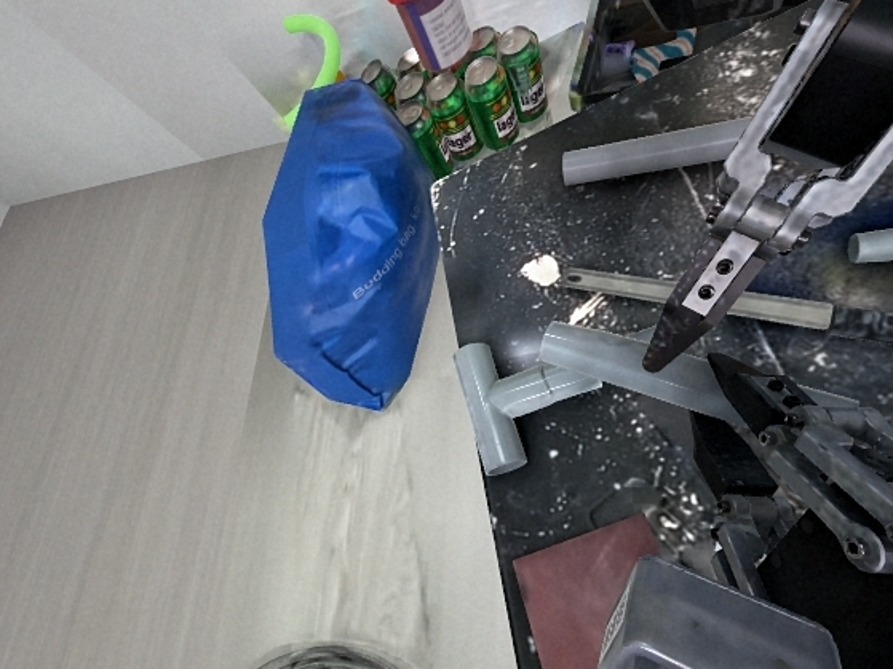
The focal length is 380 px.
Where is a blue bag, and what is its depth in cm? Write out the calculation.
Position in the image: (337, 294)
Opposite edges: (317, 391), (381, 99)
Size in the image = √((381 − 317)² + (391 − 99)²) = 299 px
Physical size ≈ 42.4 cm
Depth = focal length × physical size / size in the image = 380 × 42.4 / 299 = 53.9 cm
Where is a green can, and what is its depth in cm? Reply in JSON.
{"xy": [408, 112], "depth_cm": 60.7}
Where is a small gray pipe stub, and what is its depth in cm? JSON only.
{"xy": [876, 245], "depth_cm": 25.2}
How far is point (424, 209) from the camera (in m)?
0.55
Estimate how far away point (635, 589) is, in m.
0.09
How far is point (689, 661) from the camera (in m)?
0.08
